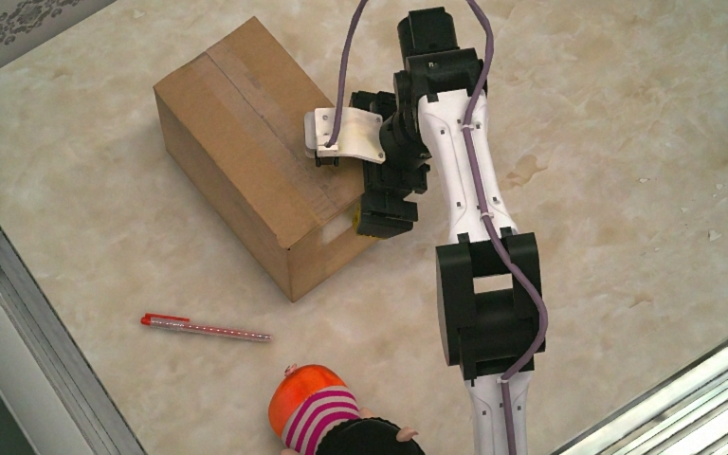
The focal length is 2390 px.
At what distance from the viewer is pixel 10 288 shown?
102.08 inches

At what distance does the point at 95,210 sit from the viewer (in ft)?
8.518

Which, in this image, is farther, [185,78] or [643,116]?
[643,116]

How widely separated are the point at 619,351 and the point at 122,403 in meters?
0.528

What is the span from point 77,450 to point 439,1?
1.079 meters

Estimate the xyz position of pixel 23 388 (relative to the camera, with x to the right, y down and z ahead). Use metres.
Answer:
(-0.283, 0.134, 1.988)

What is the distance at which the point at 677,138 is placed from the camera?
2.619m

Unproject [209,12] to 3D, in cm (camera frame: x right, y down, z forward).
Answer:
(-17.3, -24.1, 268.0)

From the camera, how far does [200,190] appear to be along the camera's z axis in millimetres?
2589

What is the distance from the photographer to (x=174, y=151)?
257.8cm

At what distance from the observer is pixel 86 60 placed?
2.661m

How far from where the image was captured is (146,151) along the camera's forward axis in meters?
2.621

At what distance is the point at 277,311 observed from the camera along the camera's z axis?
2552mm

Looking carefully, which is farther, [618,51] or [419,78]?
[618,51]

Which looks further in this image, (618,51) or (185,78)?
(618,51)

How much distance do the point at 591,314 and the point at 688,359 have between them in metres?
0.113

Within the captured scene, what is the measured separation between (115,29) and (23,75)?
0.114m

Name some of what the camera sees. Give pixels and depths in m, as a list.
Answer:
- red pen (190,328): 2.536 m
